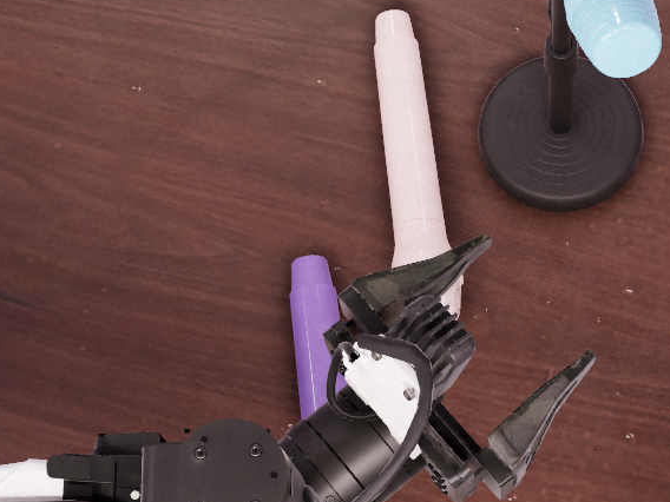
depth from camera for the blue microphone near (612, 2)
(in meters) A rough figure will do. 1.1 m
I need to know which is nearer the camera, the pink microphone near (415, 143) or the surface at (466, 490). the surface at (466, 490)
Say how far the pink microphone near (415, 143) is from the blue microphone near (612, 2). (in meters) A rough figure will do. 0.4 m
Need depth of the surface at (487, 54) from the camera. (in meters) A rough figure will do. 1.6 m
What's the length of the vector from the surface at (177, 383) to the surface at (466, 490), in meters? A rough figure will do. 0.4 m
